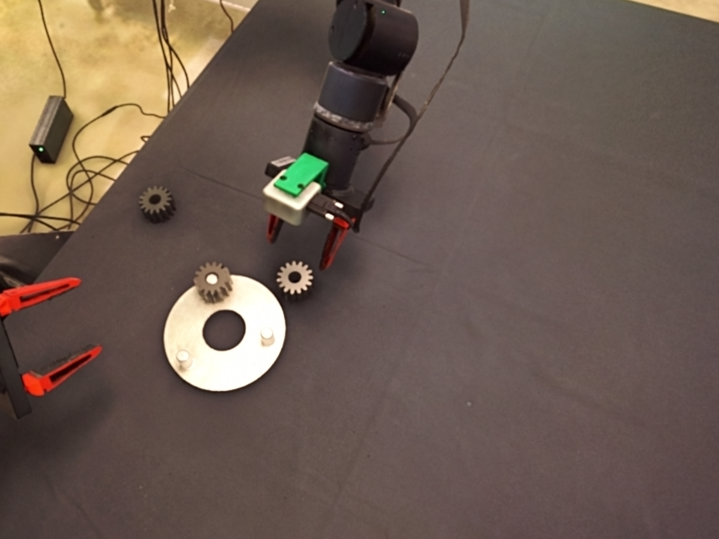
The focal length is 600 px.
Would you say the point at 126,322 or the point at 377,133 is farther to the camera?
the point at 377,133

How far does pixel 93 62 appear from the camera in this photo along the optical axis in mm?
2084

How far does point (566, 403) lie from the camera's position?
658mm

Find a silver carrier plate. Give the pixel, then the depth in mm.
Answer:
(199, 370), 655 mm

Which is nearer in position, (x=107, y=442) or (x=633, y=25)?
(x=107, y=442)

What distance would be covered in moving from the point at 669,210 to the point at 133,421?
26.50 inches

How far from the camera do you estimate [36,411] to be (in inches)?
25.10

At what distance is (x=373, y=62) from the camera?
539 mm

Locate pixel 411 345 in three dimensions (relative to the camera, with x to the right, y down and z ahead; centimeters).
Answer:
(5.6, 8.2, 68.2)

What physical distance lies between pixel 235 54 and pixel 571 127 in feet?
1.624

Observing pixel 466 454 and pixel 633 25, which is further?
pixel 633 25

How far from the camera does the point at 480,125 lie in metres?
0.824

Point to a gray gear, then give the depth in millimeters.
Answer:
[162, 209], 727 millimeters

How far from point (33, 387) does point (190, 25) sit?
199.7 centimetres

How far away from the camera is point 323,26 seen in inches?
35.85

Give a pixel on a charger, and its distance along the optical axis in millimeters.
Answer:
(58,112), 1864 millimeters

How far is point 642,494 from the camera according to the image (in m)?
0.622

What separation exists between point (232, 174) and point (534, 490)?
50.5 cm

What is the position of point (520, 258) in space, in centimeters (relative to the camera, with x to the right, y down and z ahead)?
(18.8, -1.5, 73.4)

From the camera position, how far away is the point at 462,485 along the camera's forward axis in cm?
62.0
